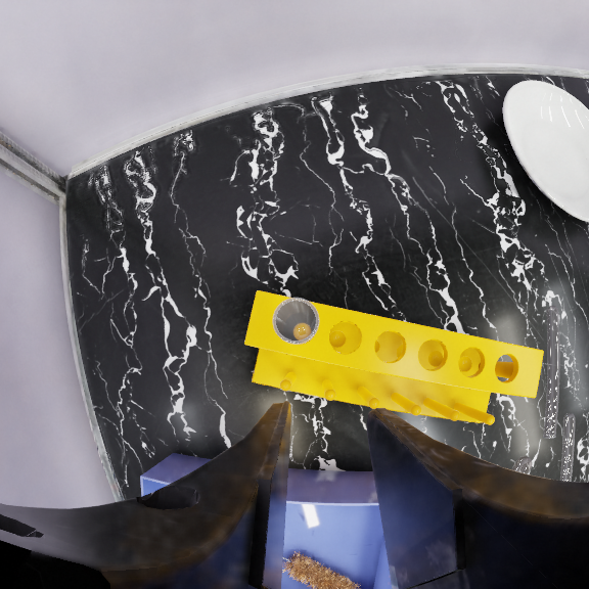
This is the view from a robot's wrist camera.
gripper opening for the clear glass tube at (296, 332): 1.9 cm
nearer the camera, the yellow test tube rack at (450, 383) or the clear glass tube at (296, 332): the yellow test tube rack
